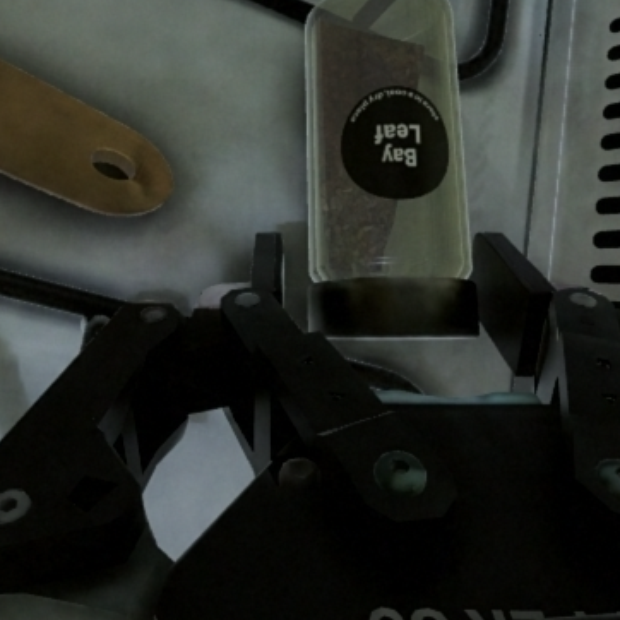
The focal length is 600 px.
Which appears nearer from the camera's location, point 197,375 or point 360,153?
point 197,375

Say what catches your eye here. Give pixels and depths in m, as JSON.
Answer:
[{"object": "spice jar", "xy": [386, 202], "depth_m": 0.144}]

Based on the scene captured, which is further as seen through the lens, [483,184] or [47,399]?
[483,184]

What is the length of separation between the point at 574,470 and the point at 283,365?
0.134 ft

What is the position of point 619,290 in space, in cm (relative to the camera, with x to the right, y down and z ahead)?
(8.8, -0.7, 18.3)

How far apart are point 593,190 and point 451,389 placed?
0.076m

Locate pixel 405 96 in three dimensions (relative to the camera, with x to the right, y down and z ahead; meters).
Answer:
(0.023, -0.053, 0.146)

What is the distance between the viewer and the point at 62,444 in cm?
8.4

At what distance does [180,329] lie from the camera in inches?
4.55

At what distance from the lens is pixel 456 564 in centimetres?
7.6

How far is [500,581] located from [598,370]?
40 mm

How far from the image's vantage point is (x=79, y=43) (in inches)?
6.01

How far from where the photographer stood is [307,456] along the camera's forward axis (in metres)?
0.091

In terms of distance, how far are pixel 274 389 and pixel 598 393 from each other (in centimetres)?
4.7

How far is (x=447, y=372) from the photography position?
0.197 m

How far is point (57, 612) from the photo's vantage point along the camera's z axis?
74mm

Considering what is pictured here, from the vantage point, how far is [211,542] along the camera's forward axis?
0.076 meters

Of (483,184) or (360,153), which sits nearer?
(360,153)
